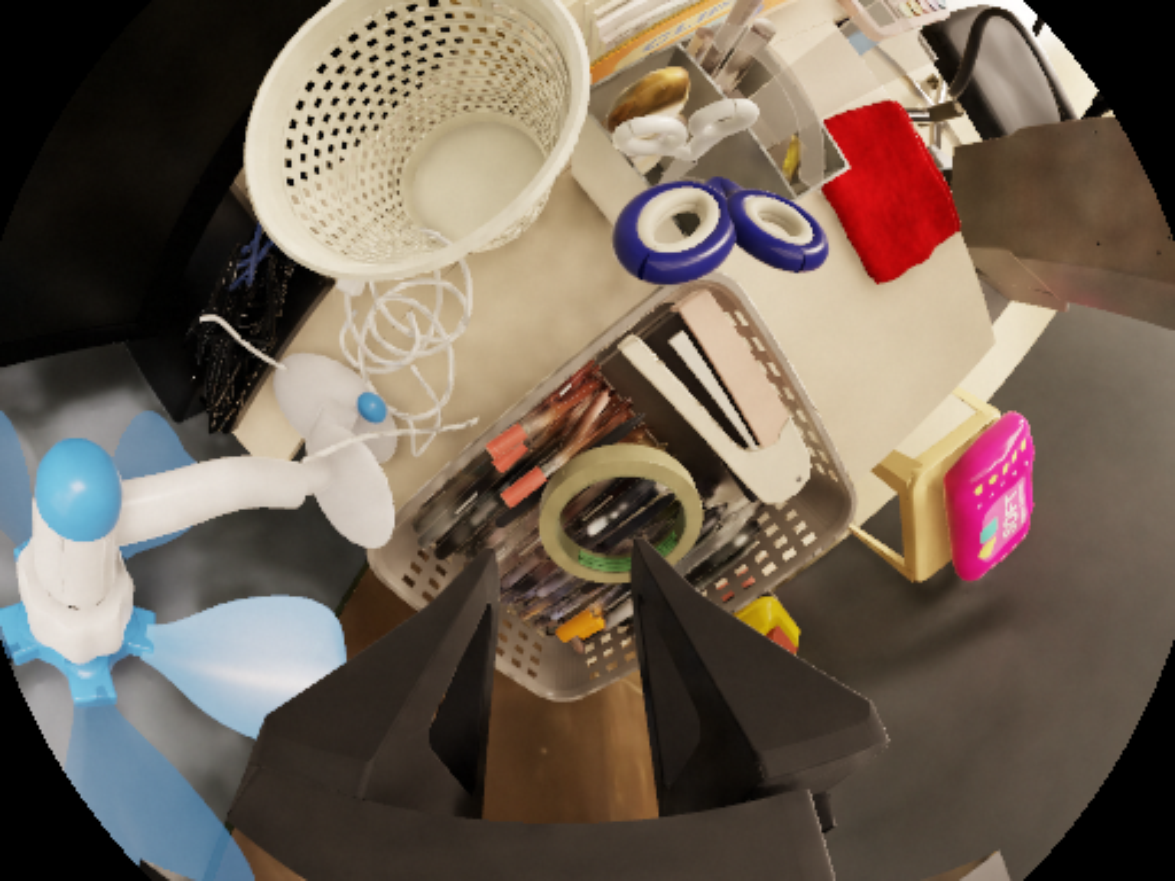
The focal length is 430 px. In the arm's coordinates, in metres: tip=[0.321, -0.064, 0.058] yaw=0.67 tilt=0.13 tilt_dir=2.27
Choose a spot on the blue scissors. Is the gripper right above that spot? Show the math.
Blue scissors: pixel (707, 244)
Going straight down, the gripper lands at: (567, 409)
Offset right in the picture ≈ 0.040 m
Offset up in the picture ≈ 0.083 m
Picture right, in the arm's axes = (cos(yaw), sin(yaw)) = (cos(0.67), sin(0.67)) = (0.784, 0.621)
Picture up, in the arm's axes = (-sin(yaw), cos(yaw)) = (-0.621, 0.784)
Move = offset right × picture right + offset up × picture up = 0.040 × (0.784, 0.621) + 0.083 × (-0.621, 0.784) = (-0.020, 0.090) m
Target = tip + move = (0.321, -0.064) + (-0.020, 0.090) = (0.301, 0.026) m
Distance to move = √((-0.020)² + 0.090²) = 0.092 m
Lined up (within 0.02 m)? 0.092 ≥ 0.02, so no
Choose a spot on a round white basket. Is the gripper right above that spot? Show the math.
Round white basket: pixel (462, 184)
Going straight down, the gripper lands at: (567, 409)
Offset right in the picture ≈ -0.071 m
Offset up in the picture ≈ 0.143 m
Picture right, in the arm's axes = (cos(yaw), sin(yaw)) = (cos(0.67), sin(0.67)) = (0.784, 0.621)
Picture up, in the arm's axes = (-sin(yaw), cos(yaw)) = (-0.621, 0.784)
Move = offset right × picture right + offset up × picture up = -0.071 × (0.784, 0.621) + 0.143 × (-0.621, 0.784) = (-0.144, 0.068) m
Target = tip + move = (0.321, -0.064) + (-0.144, 0.068) = (0.177, 0.004) m
Distance to move = √((-0.144)² + 0.068²) = 0.159 m
Lined up (within 0.02 m)? 0.159 ≥ 0.02, so no
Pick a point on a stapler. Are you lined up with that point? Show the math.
Stapler: pixel (675, 349)
Going straight down, the gripper lands at: (567, 409)
Offset right in the picture ≈ 0.060 m
Offset up in the picture ≈ 0.035 m
Picture right, in the arm's axes = (cos(yaw), sin(yaw)) = (cos(0.67), sin(0.67)) = (0.784, 0.621)
Picture up, in the arm's axes = (-sin(yaw), cos(yaw)) = (-0.621, 0.784)
Move = offset right × picture right + offset up × picture up = 0.060 × (0.784, 0.621) + 0.035 × (-0.621, 0.784) = (0.025, 0.065) m
Target = tip + move = (0.321, -0.064) + (0.025, 0.065) = (0.346, 0.001) m
Distance to move = √(0.025² + 0.065²) = 0.070 m
Lined up (within 0.02 m)? 0.070 ≥ 0.02, so no
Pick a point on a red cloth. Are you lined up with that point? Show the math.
Red cloth: pixel (882, 157)
Going straight down, the gripper lands at: (567, 409)
Offset right in the picture ≈ 0.240 m
Offset up in the picture ≈ 0.198 m
Picture right, in the arm's axes = (cos(yaw), sin(yaw)) = (cos(0.67), sin(0.67)) = (0.784, 0.621)
Picture up, in the arm's axes = (-sin(yaw), cos(yaw)) = (-0.621, 0.784)
Move = offset right × picture right + offset up × picture up = 0.240 × (0.784, 0.621) + 0.198 × (-0.621, 0.784) = (0.065, 0.304) m
Target = tip + move = (0.321, -0.064) + (0.065, 0.304) = (0.386, 0.240) m
Distance to move = √(0.065² + 0.304²) = 0.311 m
Lined up (within 0.02 m)? 0.311 ≥ 0.02, so no
